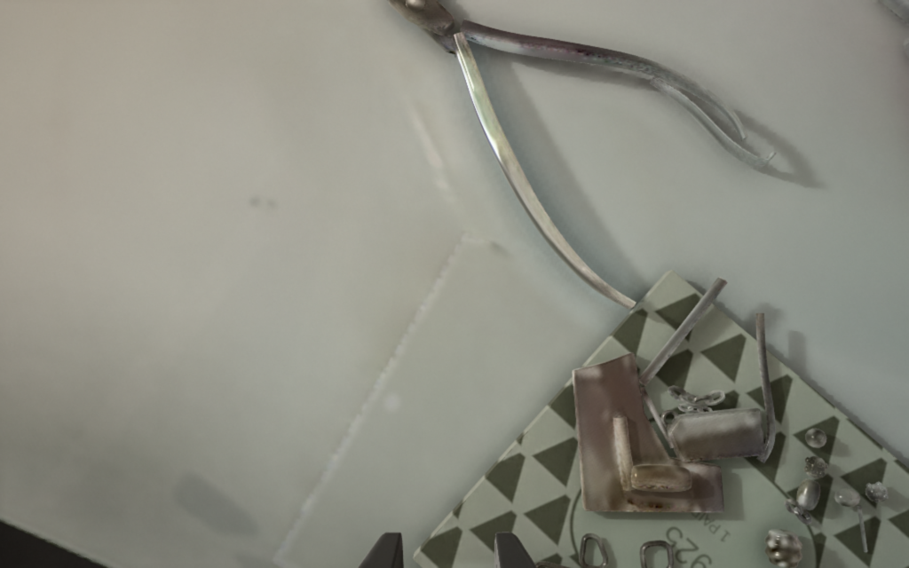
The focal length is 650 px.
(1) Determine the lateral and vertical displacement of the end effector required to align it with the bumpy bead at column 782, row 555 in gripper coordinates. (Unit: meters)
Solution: Move the gripper 0.075 m right and 0.030 m down.
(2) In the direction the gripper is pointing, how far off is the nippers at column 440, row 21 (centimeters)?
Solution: Around 9.3 cm to go.
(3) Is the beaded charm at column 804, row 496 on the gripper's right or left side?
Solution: right
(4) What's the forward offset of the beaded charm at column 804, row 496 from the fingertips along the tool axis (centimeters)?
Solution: 4.1 cm along the approach axis.
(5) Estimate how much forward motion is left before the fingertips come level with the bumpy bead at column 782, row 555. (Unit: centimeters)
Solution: Around 3.3 cm to go.
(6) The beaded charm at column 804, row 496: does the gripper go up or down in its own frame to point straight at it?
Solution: The gripper should go down.
